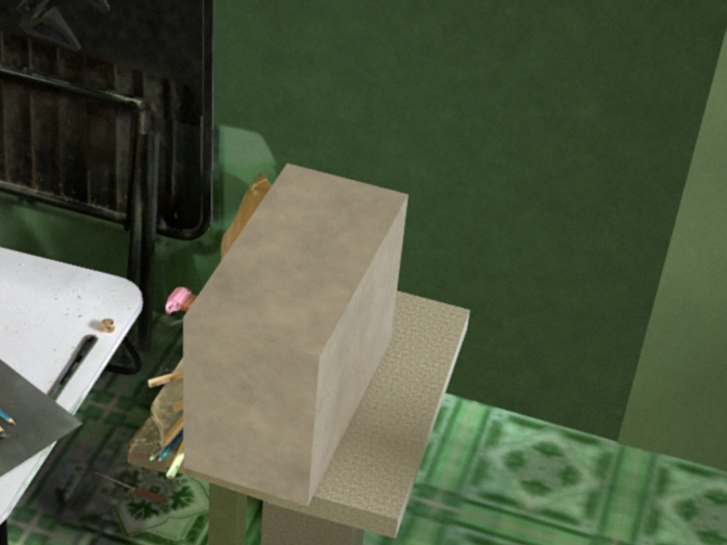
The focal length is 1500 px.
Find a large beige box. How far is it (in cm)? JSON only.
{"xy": [281, 355], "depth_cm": 205.0}
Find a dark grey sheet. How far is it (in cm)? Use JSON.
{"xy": [46, 419], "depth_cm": 235.7}
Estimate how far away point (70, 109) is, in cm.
274.1
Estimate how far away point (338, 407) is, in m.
2.243
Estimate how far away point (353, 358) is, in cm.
225.2
